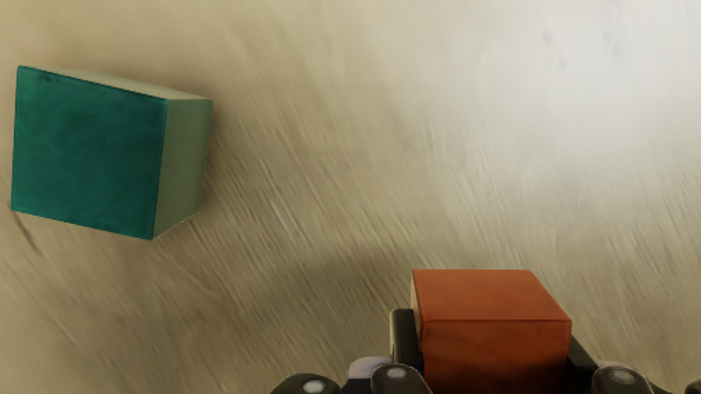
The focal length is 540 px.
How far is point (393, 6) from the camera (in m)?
0.217
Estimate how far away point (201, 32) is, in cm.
22.0
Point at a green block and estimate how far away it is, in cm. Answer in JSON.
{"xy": [154, 155], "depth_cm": 18.3}
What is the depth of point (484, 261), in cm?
24.5
